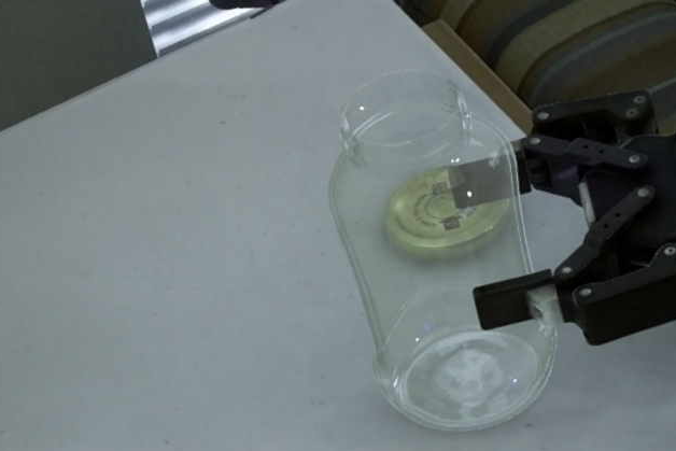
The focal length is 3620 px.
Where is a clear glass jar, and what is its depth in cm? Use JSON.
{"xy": [459, 186], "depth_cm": 164.0}
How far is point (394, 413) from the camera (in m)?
1.753
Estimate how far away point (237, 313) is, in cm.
182.9
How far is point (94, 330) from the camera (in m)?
1.840
